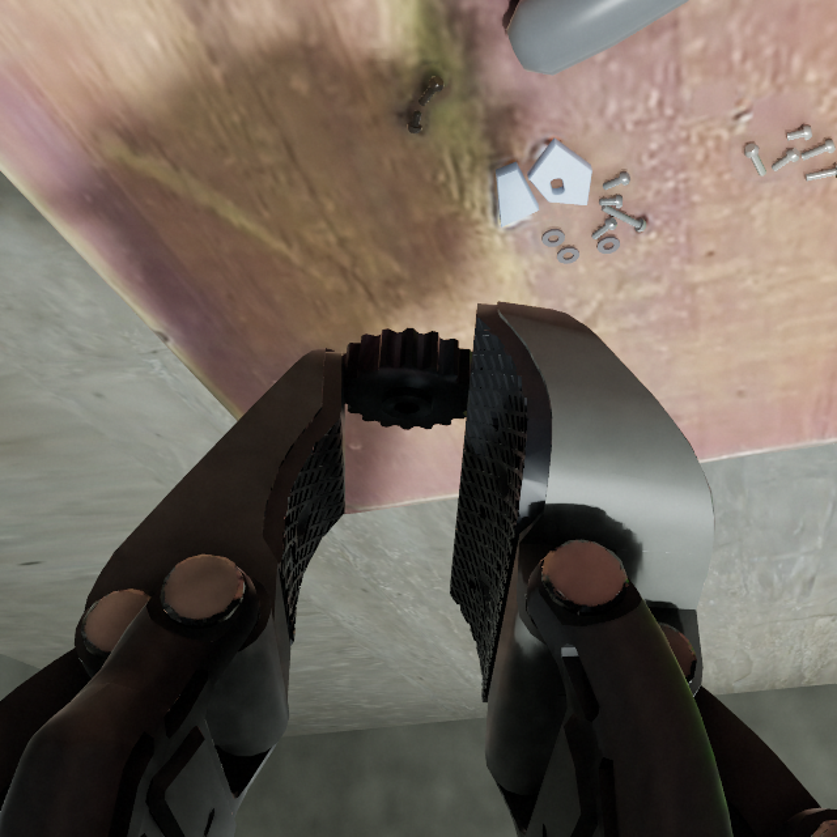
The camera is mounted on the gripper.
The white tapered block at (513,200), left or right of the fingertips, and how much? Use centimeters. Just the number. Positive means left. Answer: -2.9
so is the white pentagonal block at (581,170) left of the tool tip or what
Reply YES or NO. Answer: NO
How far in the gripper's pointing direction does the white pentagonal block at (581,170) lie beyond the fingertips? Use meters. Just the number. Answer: 0.152
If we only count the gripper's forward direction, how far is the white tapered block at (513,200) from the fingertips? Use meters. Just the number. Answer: 0.153
